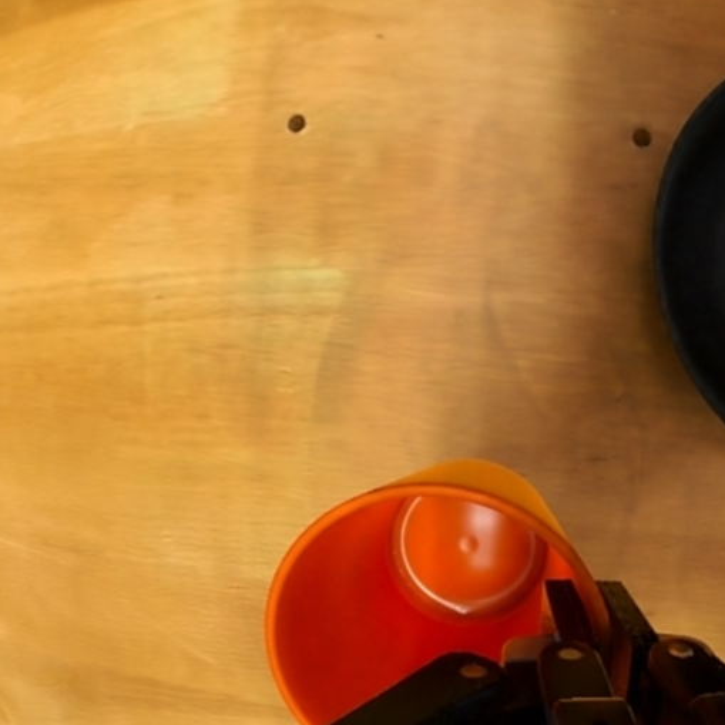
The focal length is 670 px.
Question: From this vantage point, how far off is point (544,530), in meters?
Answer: It's roughly 0.126 meters from the lens.

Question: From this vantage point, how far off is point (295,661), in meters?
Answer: It's roughly 0.150 meters from the lens.

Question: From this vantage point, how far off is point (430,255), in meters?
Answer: It's roughly 0.302 meters from the lens.

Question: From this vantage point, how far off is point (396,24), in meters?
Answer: It's roughly 0.300 meters from the lens.

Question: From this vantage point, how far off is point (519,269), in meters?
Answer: It's roughly 0.292 meters from the lens.

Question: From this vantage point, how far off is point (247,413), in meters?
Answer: It's roughly 0.328 meters from the lens.

